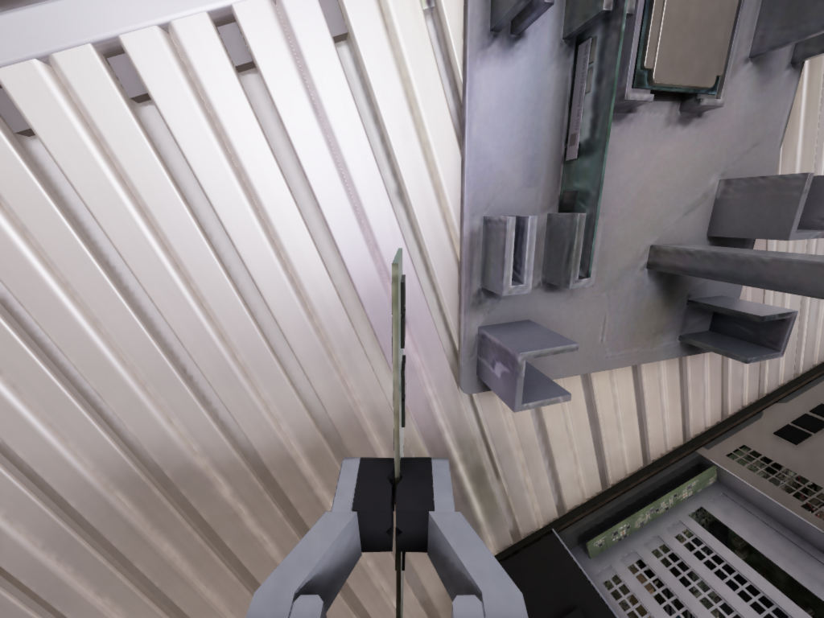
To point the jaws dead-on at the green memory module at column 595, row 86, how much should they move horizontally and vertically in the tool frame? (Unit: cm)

8 cm to the right and 11 cm up

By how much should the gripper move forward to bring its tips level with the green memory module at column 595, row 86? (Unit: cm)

About 10 cm

